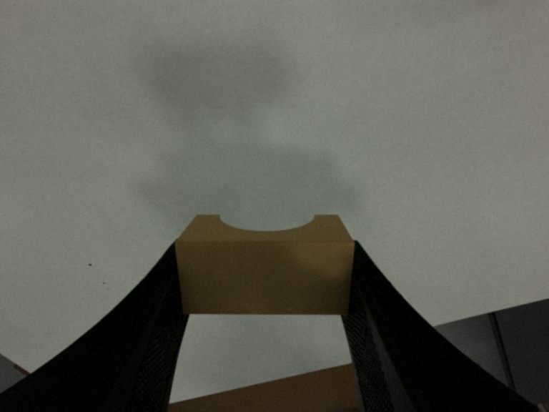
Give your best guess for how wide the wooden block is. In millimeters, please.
about 30 mm

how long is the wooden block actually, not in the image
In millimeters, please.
about 58 mm

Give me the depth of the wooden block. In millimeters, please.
about 95 mm

